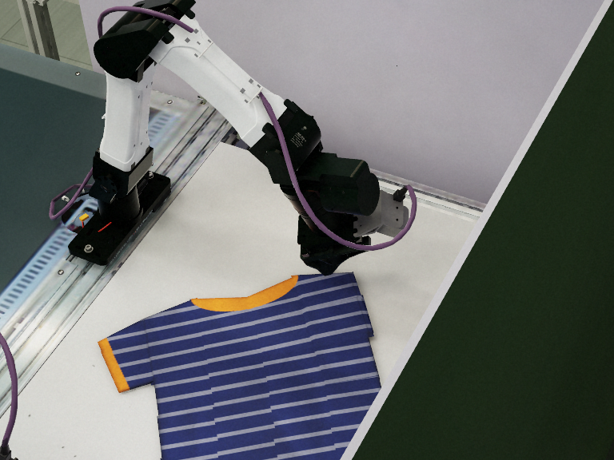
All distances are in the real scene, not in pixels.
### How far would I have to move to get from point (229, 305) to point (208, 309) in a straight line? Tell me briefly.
Straight-line distance, point (229, 305) to point (208, 309): 3 centimetres.

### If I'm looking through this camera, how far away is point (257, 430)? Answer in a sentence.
Point (257, 430) is at a depth of 176 centimetres.

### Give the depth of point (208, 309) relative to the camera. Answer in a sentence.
Seen from the camera, point (208, 309) lies at a depth of 191 centimetres.

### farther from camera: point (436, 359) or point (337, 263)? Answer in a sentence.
Between point (436, 359) and point (337, 263), the one lying at greater depth is point (337, 263).

